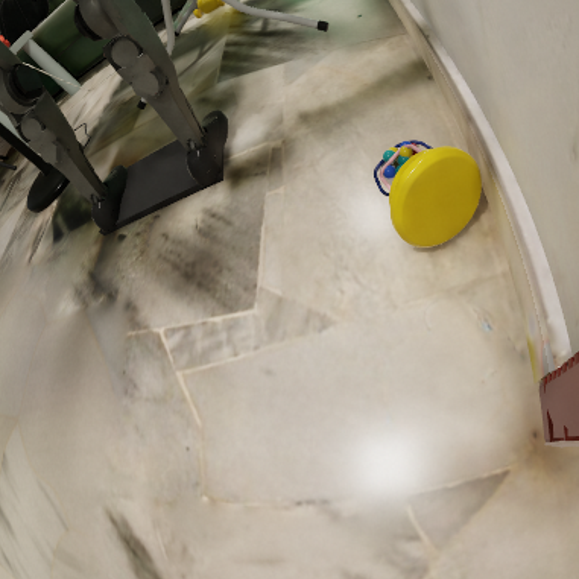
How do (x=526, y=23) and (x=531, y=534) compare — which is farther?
(x=531, y=534)

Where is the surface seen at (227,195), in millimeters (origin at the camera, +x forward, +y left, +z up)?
(634, 110, 166)

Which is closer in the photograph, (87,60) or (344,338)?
(344,338)

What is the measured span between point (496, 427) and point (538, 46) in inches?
13.43

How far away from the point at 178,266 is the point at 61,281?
39.0 centimetres

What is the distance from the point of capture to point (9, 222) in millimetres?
1158

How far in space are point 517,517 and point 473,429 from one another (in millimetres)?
112

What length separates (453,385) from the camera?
1.195 feet

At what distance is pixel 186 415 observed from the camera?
1.596 ft

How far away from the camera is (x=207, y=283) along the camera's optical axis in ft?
1.865

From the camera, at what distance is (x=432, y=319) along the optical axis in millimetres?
402

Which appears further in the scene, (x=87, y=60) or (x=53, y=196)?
(x=87, y=60)

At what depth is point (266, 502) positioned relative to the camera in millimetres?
393

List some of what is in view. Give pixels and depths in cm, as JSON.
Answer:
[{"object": "bead maze toy", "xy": [438, 178], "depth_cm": 35.6}]

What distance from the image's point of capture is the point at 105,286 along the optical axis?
683mm

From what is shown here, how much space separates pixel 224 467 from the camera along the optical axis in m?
0.433

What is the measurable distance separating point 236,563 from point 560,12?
58.2 cm

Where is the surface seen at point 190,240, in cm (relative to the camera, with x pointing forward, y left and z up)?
(62.6, 17.2, 8.3)
